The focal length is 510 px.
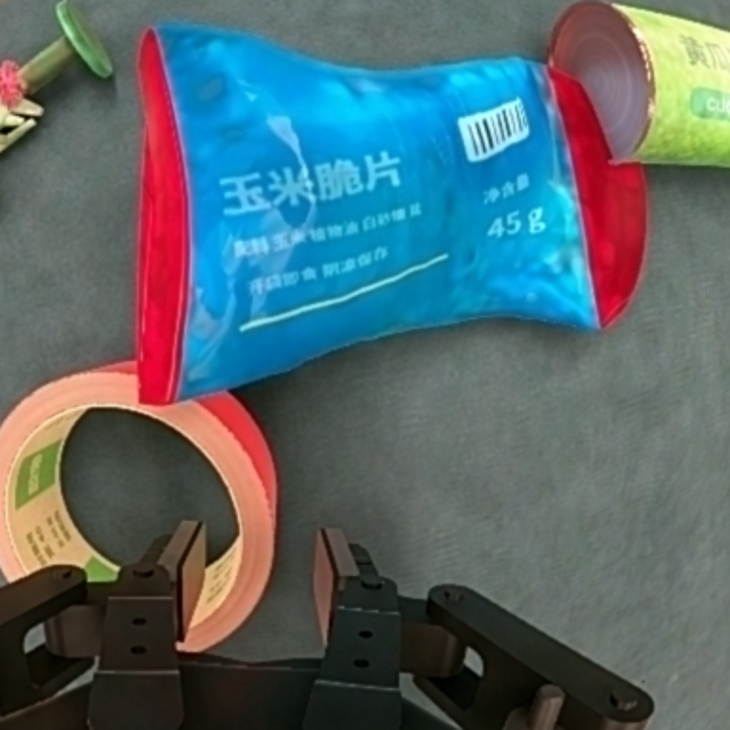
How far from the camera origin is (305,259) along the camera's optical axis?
0.407ft

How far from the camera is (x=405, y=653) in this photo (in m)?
0.101

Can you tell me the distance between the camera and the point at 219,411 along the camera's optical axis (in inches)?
5.78

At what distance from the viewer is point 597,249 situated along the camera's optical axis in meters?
0.174

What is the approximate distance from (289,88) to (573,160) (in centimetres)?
11.2

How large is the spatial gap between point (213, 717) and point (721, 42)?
0.260m

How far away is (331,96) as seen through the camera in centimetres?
12.1

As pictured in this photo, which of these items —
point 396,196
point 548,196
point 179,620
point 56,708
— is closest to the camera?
point 56,708

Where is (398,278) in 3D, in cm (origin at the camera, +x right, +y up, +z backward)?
(1.0, 2.4, -14.1)

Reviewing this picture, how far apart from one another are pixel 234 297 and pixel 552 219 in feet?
0.382

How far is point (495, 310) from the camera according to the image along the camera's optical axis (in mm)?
180

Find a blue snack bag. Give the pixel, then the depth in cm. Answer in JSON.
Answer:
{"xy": [261, 240], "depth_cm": 12.0}

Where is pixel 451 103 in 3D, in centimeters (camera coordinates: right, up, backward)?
(2.8, 7.7, -13.7)

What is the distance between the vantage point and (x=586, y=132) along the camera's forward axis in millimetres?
172

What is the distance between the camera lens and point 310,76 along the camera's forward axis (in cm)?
12.1

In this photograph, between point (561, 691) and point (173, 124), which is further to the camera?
point (173, 124)

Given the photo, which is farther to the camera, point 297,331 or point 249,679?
point 297,331

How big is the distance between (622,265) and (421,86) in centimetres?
9.9
